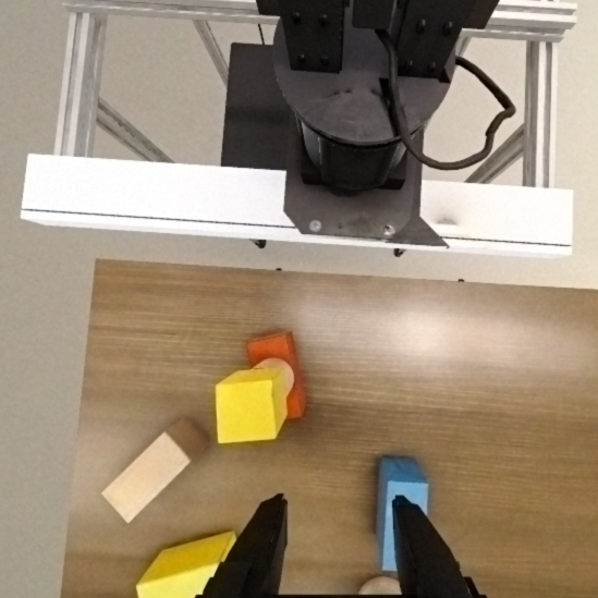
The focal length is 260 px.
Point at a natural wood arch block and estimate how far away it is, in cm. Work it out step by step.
Location: (125, 499)
Edges: (142, 453), (170, 482)
Apparent size = √((170 − 142)² + (482 − 453)²) = 40 px
Actual size ≈ 2.9 cm
Distance = focal length × actual size ÷ apparent size = 260 × 2.9 ÷ 40 = 18.9 cm
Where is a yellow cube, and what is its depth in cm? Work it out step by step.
Location: (253, 401)
Edges: (248, 370), (253, 441)
Apparent size = √((253 − 248)² + (441 − 370)²) = 71 px
Actual size ≈ 3.7 cm
Distance = focal length × actual size ÷ apparent size = 260 × 3.7 ÷ 71 = 13.5 cm
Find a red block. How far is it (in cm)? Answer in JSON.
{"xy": [294, 405], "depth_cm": 19.0}
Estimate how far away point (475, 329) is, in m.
0.223
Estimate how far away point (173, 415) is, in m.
0.218
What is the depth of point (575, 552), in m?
0.214
